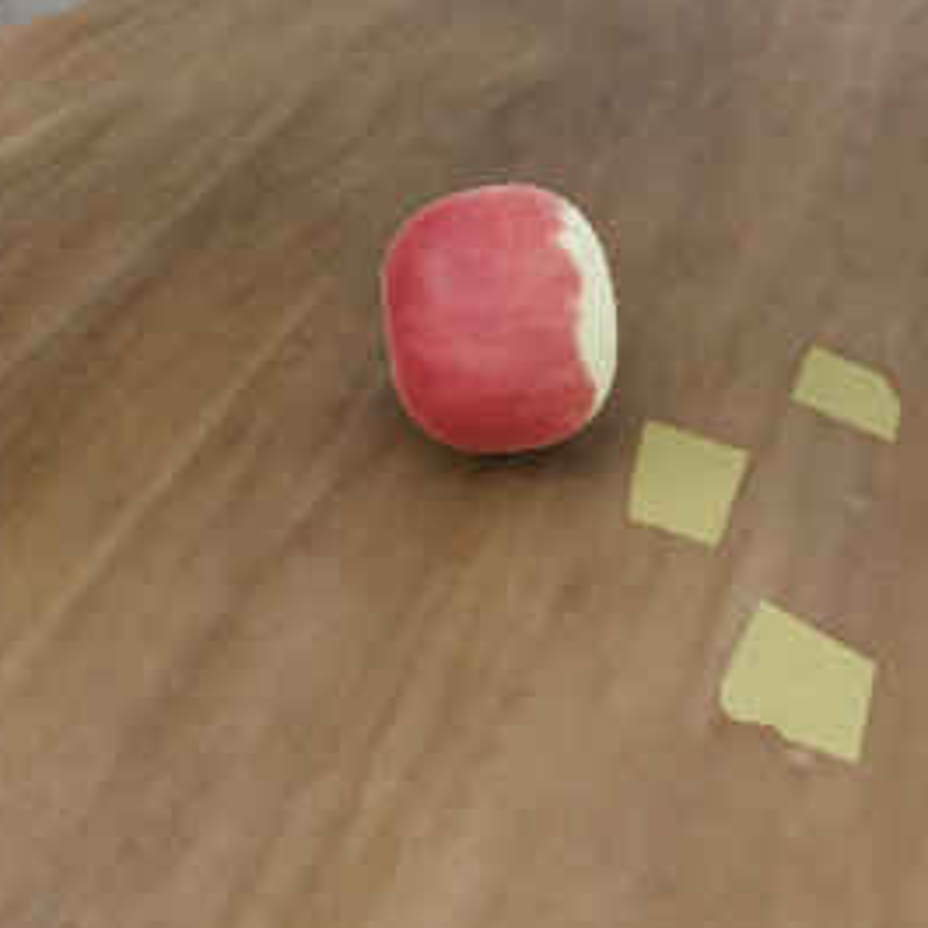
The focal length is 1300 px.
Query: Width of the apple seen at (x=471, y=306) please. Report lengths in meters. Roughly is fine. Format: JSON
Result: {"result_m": 0.06}
